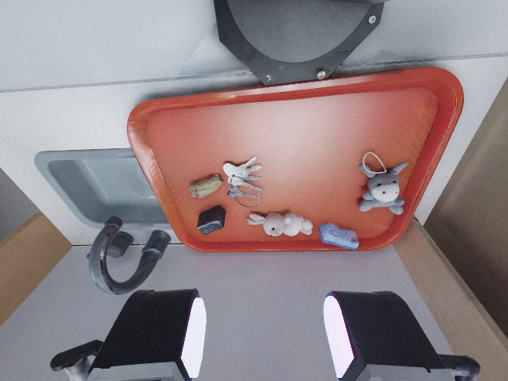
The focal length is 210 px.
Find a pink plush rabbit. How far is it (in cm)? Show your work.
Location: (288, 223)
Opposite edges: (251, 224), (312, 224)
Apparent size = 312 − 251 = 61 px
Actual size ≈ 10.8 cm
Distance = focal length × actual size / apparent size = 210 × 10.8 / 61 = 37.2 cm
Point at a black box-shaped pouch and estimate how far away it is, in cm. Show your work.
Location: (217, 220)
Opposite edges: (196, 227), (225, 213)
Apparent size = √((225 − 196)² + (227 − 213)²) = 32 px
Actual size ≈ 5.4 cm
Distance = focal length × actual size / apparent size = 210 × 5.4 / 32 = 35.4 cm
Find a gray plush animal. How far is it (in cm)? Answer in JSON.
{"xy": [390, 189], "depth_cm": 27.6}
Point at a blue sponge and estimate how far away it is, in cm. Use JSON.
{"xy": [346, 236], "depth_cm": 36.0}
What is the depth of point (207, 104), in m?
0.259
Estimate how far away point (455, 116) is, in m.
0.235
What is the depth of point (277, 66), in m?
0.221
